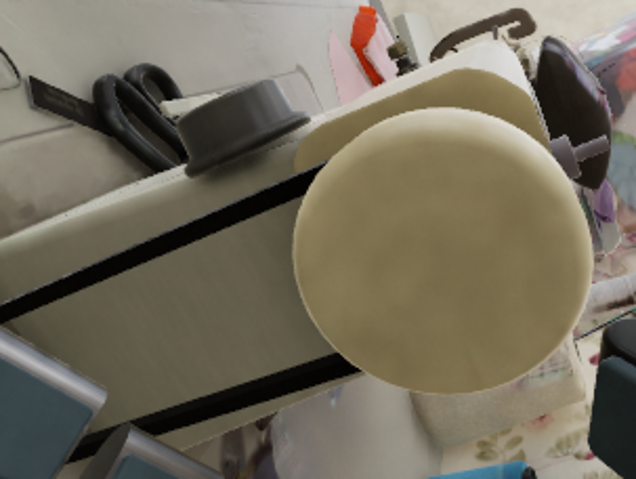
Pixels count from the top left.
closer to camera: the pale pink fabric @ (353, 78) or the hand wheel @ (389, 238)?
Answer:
hand wheel
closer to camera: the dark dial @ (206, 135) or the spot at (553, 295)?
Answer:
spot at (553, 295)
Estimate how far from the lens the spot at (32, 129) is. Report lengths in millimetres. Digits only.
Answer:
306
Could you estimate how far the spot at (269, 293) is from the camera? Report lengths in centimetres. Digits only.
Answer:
22
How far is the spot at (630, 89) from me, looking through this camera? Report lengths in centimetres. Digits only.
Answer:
77
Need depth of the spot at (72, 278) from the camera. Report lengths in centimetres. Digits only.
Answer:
21
